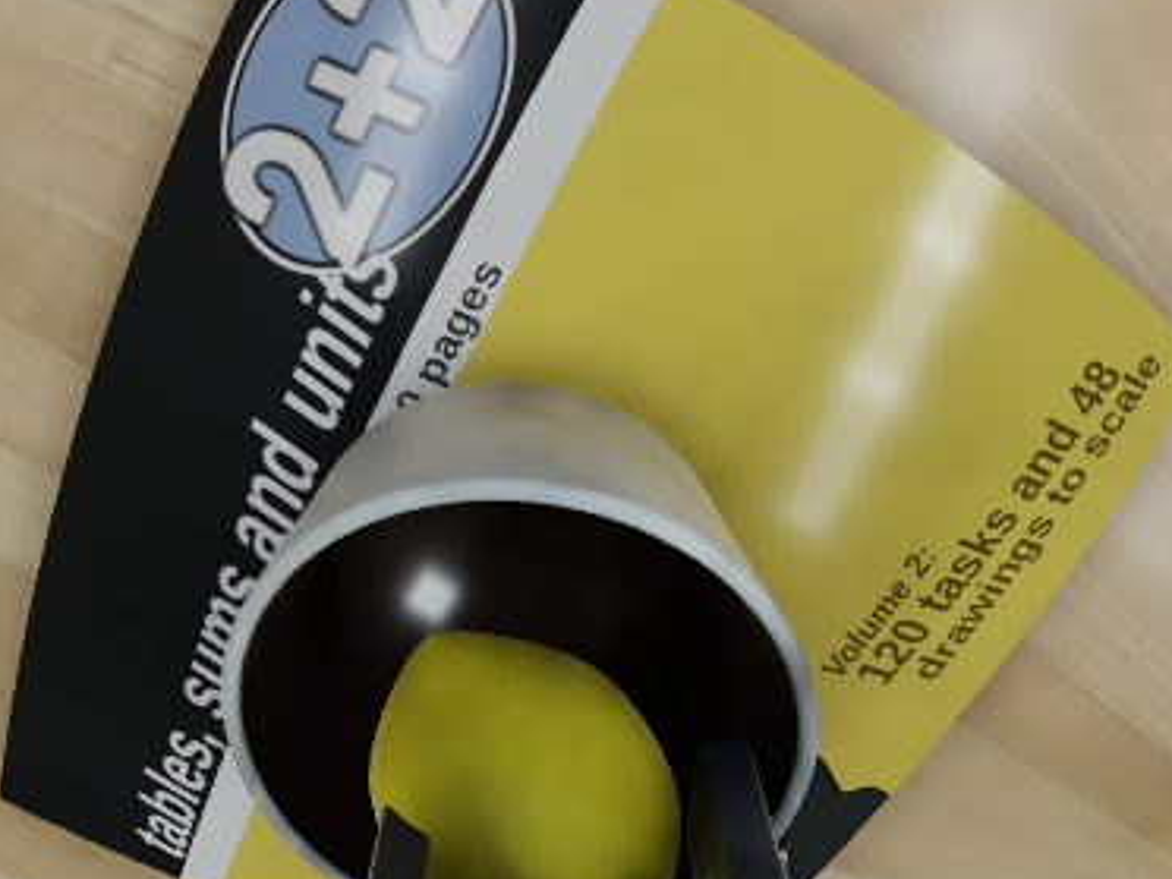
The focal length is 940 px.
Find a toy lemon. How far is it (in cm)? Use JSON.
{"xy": [515, 782], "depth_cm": 10.1}
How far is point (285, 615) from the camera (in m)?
0.15
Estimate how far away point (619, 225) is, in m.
0.15
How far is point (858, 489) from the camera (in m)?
0.17
